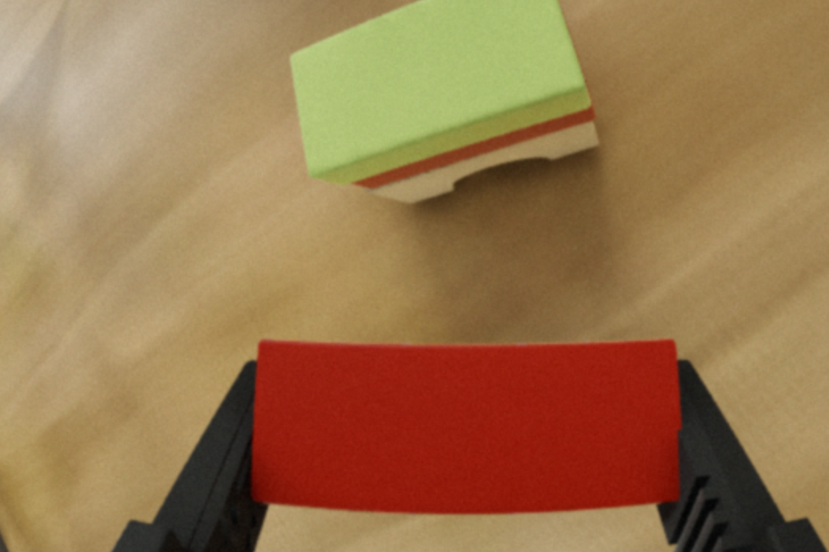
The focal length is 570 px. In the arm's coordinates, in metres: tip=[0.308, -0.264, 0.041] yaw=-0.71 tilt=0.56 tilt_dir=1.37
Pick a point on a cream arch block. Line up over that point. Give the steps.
Cream arch block: pixel (557, 149)
Where the gripper would land: (541, 343)
Gap right in the picture ≈ 0.006 m
Gap up in the picture ≈ 0.054 m
Picture right, in the arm's axes = (cos(yaw), sin(yaw)) = (cos(-0.71), sin(-0.71)) = (0.758, -0.652)
Picture up, in the arm's axes = (-sin(yaw), cos(yaw)) = (0.652, 0.758)
Move = gap right × picture right + gap up × picture up = 0.006 × (0.758, -0.652) + 0.054 × (0.652, 0.758) = (0.040, 0.037) m
New position = tip + move = (0.308, -0.264) + (0.040, 0.037) = (0.348, -0.227) m
Distance to move = √(0.040² + 0.037²) = 0.054 m
Already lined up (within 0.02 m)? 0.054 ≥ 0.02, so no
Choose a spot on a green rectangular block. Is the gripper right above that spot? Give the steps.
Green rectangular block: pixel (463, 53)
Where the gripper would land: (541, 343)
Gap right in the picture ≈ -0.005 m
Gap up in the picture ≈ 0.064 m
Picture right, in the arm's axes = (cos(yaw), sin(yaw)) = (cos(-0.71), sin(-0.71)) = (0.758, -0.652)
Picture up, in the arm's axes = (-sin(yaw), cos(yaw)) = (0.652, 0.758)
Move = gap right × picture right + gap up × picture up = -0.005 × (0.758, -0.652) + 0.064 × (0.652, 0.758) = (0.038, 0.052) m
New position = tip + move = (0.308, -0.264) + (0.038, 0.052) = (0.346, -0.212) m
Distance to move = √(0.038² + 0.052²) = 0.064 m
Lined up (within 0.02 m)? 0.064 ≥ 0.02, so no
